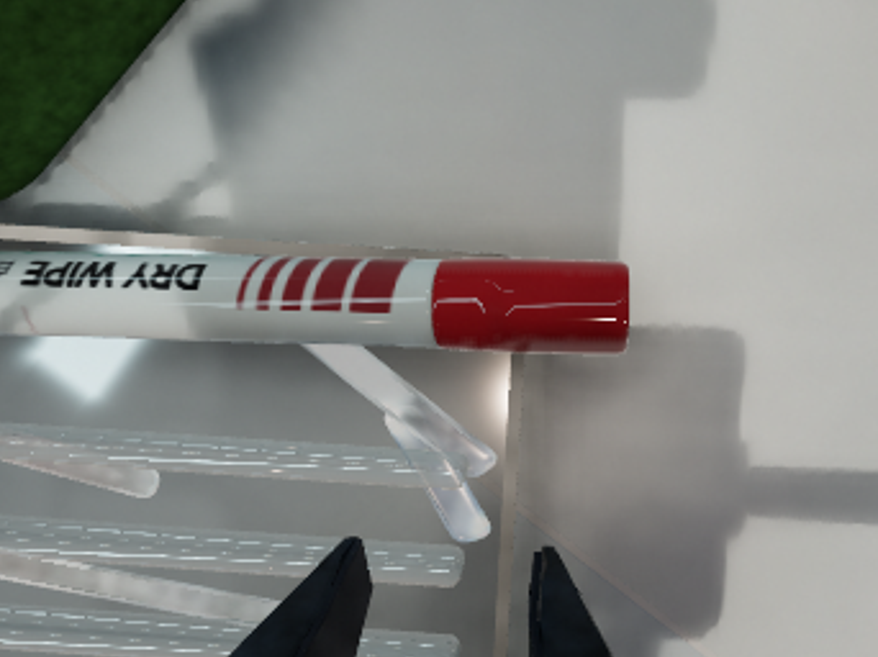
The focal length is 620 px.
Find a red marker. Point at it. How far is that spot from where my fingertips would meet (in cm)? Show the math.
Where the fingertips would meet: pixel (448, 580), depth ≈ 10.4 cm
Red marker: pixel (594, 316), depth ≈ 9.2 cm
Ahead = object depth − fingertip depth = 9.2 − 10.4 = -1.2 cm
Right of the fingertips ≈ 2.3 cm
Down from the fingertips ≈ -4.4 cm
Total distance = √(ahead² + right² + down²) = √((-1.2)² + 2.3² + (-4.4)²) = 5.1 cm
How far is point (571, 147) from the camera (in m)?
0.12
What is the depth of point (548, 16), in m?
0.12
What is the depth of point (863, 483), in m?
0.13
